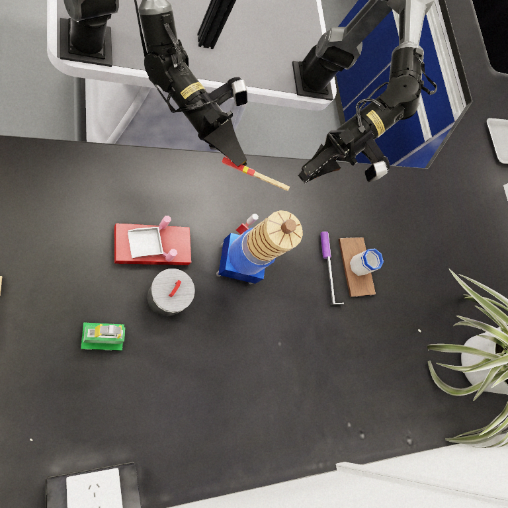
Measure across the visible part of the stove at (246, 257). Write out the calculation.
True size ≈ 11.9 cm
Edges: (228, 234), (263, 277)
Size in the image = sqrt((263 - 228)^2 + (277 - 234)^2) = 55 px
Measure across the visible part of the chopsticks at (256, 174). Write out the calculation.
True size ≈ 13.0 cm
Edges: (222, 159), (288, 188)
Size in the image = sqrt((288 - 222)^2 + (188 - 159)^2) = 72 px
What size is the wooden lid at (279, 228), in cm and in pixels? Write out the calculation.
True size ≈ 7.2 cm
Edges: (269, 216), (295, 246)
Size in the image = sqrt((295 - 269)^2 + (246 - 216)^2) = 40 px
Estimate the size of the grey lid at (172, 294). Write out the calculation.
True size ≈ 8.6 cm
Edges: (172, 268), (172, 311)
Size in the image = 311 - 268 = 43 px
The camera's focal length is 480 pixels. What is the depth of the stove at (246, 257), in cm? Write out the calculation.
Distance = focal length * true size / size in the image = 480 * 11.9 / 55 = 103.9 cm
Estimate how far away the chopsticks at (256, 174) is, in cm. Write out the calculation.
Distance = focal length * true size / size in the image = 480 * 13.0 / 72 = 86.7 cm
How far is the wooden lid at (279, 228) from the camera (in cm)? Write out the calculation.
Distance = focal length * true size / size in the image = 480 * 7.2 / 40 = 86.4 cm
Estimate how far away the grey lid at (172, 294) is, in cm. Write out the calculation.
Distance = focal length * true size / size in the image = 480 * 8.6 / 43 = 96.0 cm
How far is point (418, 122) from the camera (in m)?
1.849
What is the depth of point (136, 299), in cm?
97.7
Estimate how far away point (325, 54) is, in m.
1.199
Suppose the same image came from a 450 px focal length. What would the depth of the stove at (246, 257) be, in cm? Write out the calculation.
Distance = focal length * true size / size in the image = 450 * 11.9 / 55 = 97.4 cm
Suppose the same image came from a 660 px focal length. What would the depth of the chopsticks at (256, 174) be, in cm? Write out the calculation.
Distance = focal length * true size / size in the image = 660 * 13.0 / 72 = 119.2 cm
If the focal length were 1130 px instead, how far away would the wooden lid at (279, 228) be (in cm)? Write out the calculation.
Distance = focal length * true size / size in the image = 1130 * 7.2 / 40 = 203.4 cm
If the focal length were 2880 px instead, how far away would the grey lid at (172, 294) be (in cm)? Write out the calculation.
Distance = focal length * true size / size in the image = 2880 * 8.6 / 43 = 576.0 cm
